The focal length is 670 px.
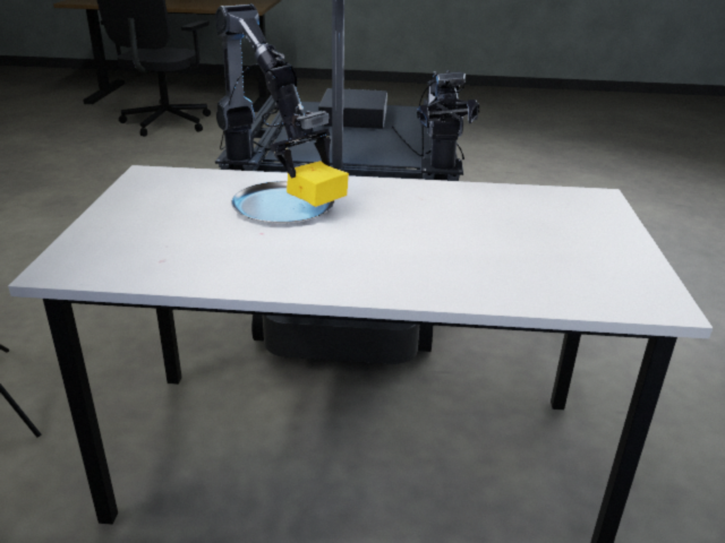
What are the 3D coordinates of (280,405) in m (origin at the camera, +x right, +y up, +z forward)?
(-0.268, -0.438, 2.187)

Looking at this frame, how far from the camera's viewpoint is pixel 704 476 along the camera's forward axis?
6.428 ft

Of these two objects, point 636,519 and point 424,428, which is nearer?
point 636,519

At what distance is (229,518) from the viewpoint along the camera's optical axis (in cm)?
178.9

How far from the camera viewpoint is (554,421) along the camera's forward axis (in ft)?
7.060

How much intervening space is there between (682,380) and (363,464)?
1.198 meters

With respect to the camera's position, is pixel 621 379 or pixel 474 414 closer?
pixel 474 414

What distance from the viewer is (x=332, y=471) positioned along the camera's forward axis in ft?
6.380

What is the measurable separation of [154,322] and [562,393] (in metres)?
1.520

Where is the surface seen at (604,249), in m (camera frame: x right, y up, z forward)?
(0.566, 0.052, 1.569)

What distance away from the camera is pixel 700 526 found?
1.803m

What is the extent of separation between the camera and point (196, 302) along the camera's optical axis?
4.424 ft

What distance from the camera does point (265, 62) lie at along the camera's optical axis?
1.638 metres

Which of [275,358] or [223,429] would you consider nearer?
[223,429]

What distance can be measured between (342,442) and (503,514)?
515 mm

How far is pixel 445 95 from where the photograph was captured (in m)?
1.762

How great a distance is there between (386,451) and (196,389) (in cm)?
68.6
